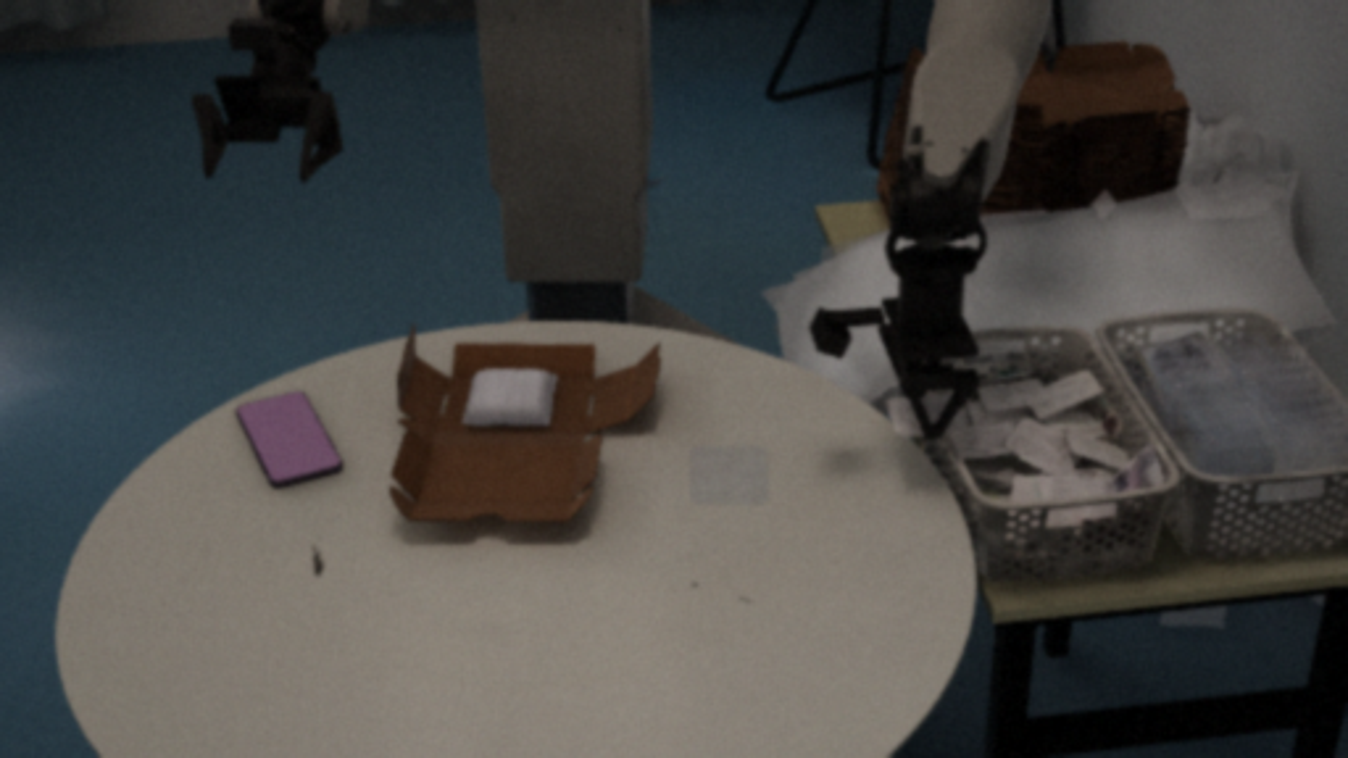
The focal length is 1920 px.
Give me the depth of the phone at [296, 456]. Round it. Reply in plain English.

Somewhere near 181 centimetres.

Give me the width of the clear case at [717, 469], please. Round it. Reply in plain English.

About 7 centimetres across.

